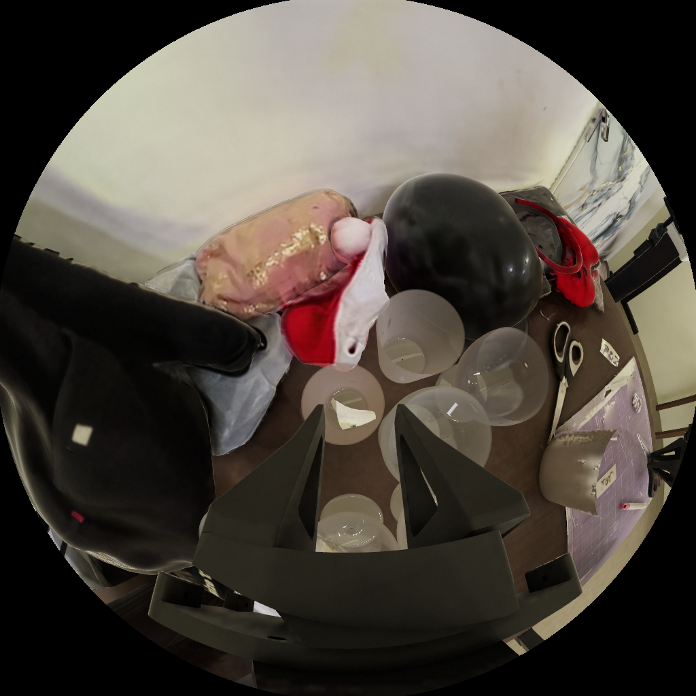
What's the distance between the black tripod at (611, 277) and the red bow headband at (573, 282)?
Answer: 24.5 in
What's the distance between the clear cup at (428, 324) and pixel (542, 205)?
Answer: 14.1 in
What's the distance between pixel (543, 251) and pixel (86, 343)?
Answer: 20.6 in
